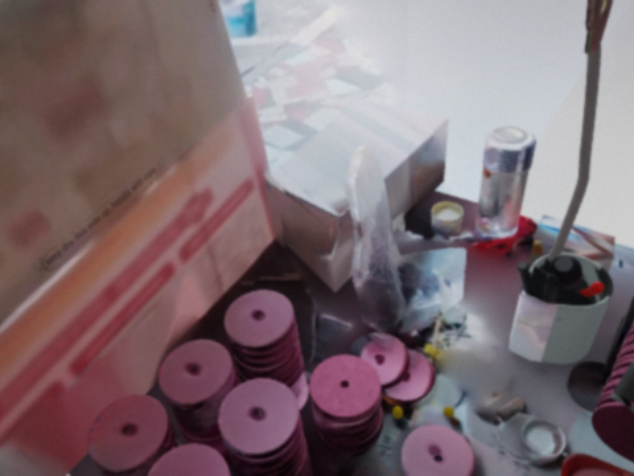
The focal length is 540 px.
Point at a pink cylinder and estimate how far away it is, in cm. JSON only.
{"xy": [126, 426], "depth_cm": 58.7}
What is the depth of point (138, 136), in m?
0.67
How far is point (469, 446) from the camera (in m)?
0.67
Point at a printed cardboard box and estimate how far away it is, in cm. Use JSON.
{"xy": [141, 299], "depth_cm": 75.2}
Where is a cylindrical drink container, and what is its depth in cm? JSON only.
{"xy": [503, 216], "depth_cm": 89.8}
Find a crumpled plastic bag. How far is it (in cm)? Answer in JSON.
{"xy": [399, 296], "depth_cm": 81.6}
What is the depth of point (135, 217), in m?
0.70
